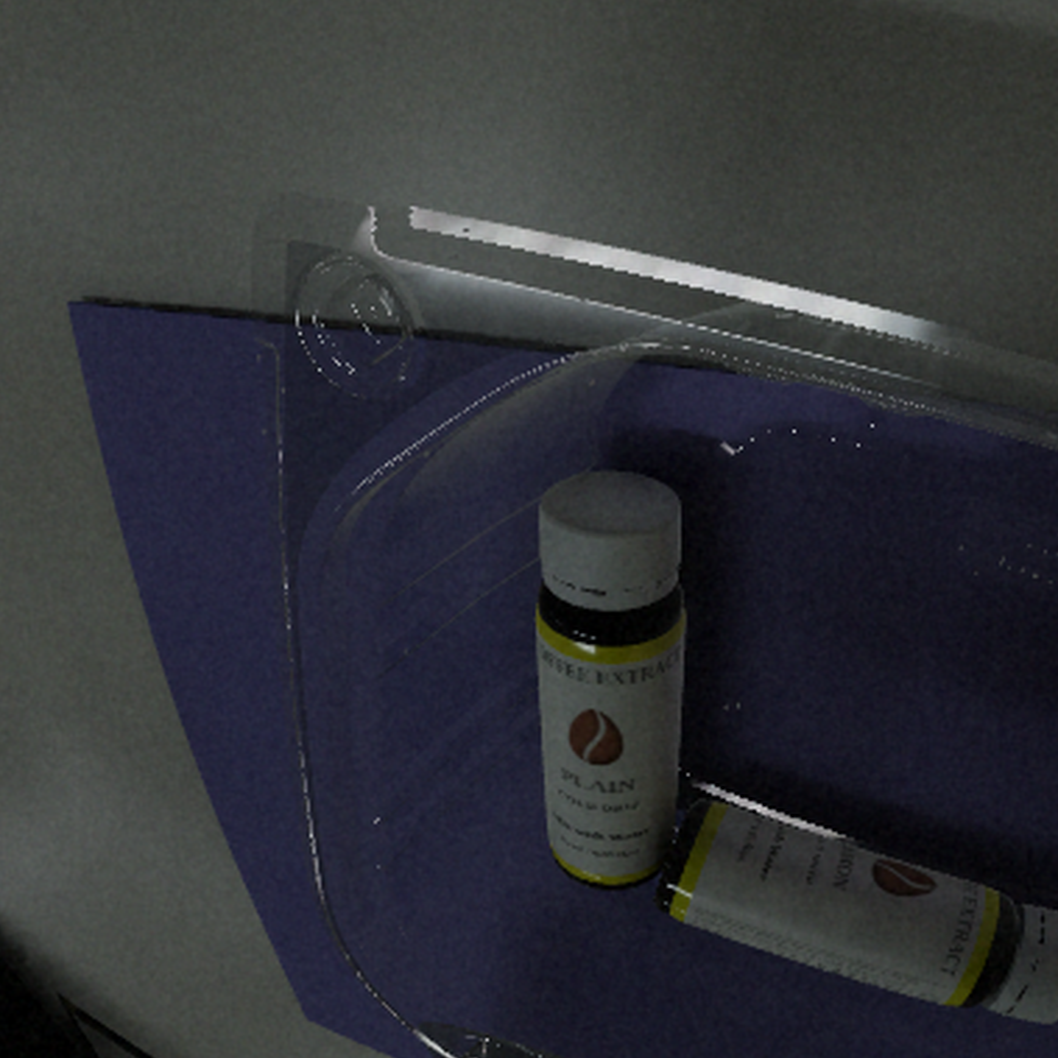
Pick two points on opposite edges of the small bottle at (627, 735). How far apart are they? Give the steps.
True span ≈ 2.3 cm
Edge pixels: (542, 735), (681, 735)
Apparent span = 681 - 542 = 139 px
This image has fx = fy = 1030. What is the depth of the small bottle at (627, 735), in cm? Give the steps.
Distance = focal length × true span / apparent span = 1030 × 2.3 / 139 = 17.0 cm
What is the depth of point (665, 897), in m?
0.167
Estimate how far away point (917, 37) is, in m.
0.128
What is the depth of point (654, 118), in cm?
14.4
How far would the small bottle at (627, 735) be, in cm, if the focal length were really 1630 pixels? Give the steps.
Distance = focal length × true span / apparent span = 1630 × 2.3 / 139 = 27.0 cm
